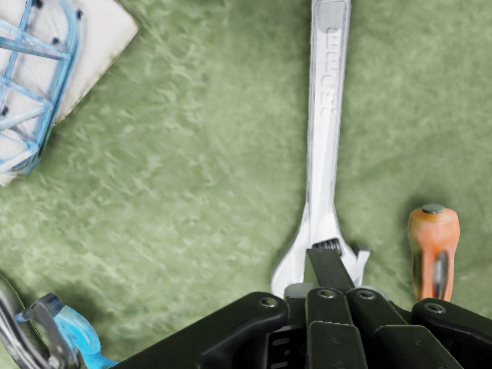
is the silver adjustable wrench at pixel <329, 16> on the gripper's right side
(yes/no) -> Yes.
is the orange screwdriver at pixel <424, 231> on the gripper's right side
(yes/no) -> Yes.
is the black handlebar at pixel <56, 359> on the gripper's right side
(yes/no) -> No.
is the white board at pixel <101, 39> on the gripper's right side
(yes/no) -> No.
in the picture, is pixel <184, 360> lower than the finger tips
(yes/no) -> Yes.
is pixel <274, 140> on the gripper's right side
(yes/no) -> No.
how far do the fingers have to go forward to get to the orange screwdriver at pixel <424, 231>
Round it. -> 4 inches.
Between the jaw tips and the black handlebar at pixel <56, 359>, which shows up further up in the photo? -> The jaw tips.
